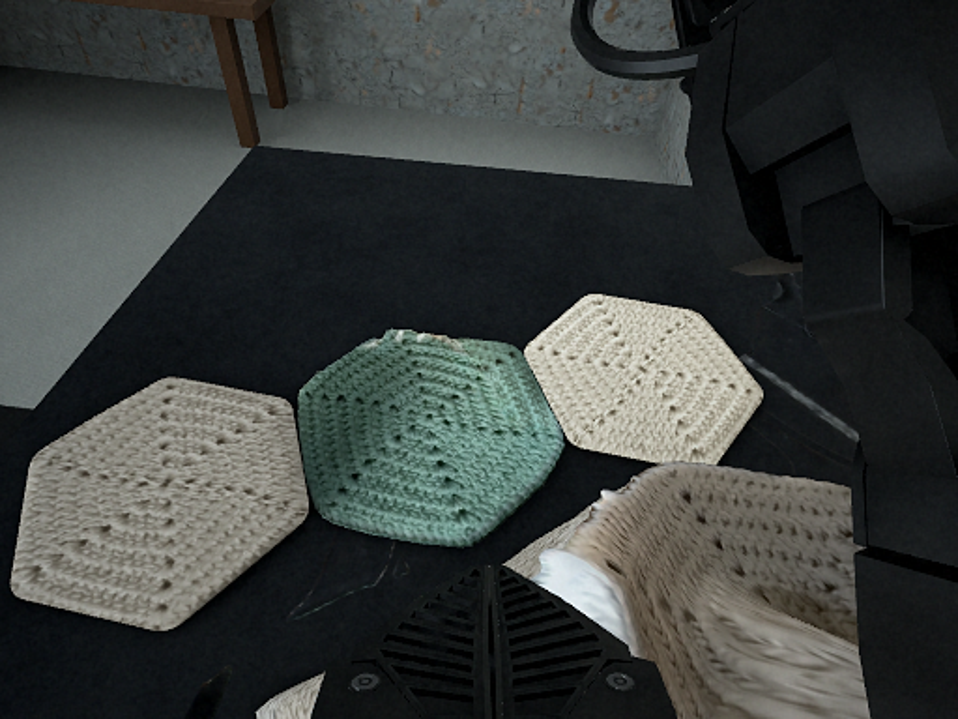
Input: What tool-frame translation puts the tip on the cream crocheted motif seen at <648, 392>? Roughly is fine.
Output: Right by 0.12 m, up by 0.02 m, forward by 0.27 m.
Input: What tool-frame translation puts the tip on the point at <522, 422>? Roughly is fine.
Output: Right by 0.03 m, up by 0.01 m, forward by 0.25 m.
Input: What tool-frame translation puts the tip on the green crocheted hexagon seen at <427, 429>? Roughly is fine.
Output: Left by 0.04 m, up by 0.00 m, forward by 0.24 m.
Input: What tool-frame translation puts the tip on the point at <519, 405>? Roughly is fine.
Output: Right by 0.02 m, up by 0.02 m, forward by 0.26 m.
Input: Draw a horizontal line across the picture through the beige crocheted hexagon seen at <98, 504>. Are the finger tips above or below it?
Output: Below.
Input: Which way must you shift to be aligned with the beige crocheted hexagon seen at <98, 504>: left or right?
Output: Left.
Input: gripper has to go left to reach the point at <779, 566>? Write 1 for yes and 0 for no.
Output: 0
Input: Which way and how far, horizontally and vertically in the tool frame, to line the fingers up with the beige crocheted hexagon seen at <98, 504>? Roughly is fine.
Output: Left by 0.22 m, down by 0.03 m.
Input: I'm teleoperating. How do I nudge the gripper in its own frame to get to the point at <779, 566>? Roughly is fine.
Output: Right by 0.12 m, down by 0.03 m, forward by 0.10 m.
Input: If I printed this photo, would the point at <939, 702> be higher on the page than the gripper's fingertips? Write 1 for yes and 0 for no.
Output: 0.
